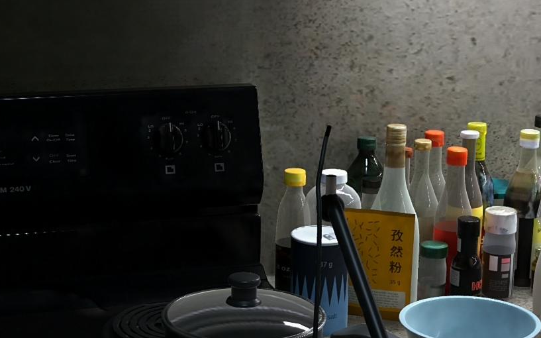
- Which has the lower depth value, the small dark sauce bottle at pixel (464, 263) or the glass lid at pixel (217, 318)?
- The glass lid.
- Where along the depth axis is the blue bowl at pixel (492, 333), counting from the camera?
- 5.9 feet.
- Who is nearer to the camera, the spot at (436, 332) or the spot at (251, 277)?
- The spot at (251, 277).
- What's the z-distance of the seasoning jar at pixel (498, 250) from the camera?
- 6.6 feet.
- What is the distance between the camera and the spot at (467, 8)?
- 7.0 feet.
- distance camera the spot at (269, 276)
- 7.0 feet.
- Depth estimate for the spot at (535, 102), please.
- 7.2 feet.
